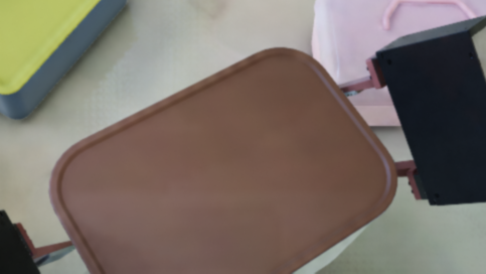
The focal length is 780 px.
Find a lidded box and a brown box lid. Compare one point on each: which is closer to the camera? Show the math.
Lidded box: pixel (97, 22), depth ≈ 91.5 cm
Brown box lid: pixel (183, 176), depth ≈ 60.5 cm
Comparison: 60.5 < 91.5
Closer: brown box lid
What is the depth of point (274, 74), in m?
0.665
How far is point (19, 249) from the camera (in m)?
0.523
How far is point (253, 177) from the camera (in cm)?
61.5
